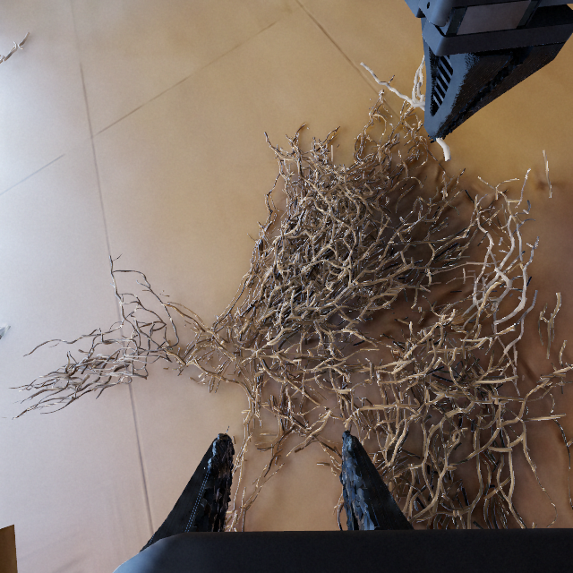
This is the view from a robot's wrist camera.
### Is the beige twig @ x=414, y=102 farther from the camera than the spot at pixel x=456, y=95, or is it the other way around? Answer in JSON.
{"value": "beige twig @ x=414, y=102"}

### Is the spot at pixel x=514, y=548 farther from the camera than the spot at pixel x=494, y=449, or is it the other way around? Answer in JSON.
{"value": "spot at pixel x=494, y=449"}

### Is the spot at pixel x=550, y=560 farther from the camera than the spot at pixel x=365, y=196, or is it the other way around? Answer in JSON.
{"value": "spot at pixel x=365, y=196"}

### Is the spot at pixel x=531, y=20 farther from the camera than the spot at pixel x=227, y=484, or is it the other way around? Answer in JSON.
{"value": "spot at pixel x=531, y=20"}

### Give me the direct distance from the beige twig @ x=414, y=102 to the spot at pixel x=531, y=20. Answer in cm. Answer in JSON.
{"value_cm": 10}

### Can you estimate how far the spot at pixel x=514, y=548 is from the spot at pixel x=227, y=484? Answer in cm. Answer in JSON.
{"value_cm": 12}

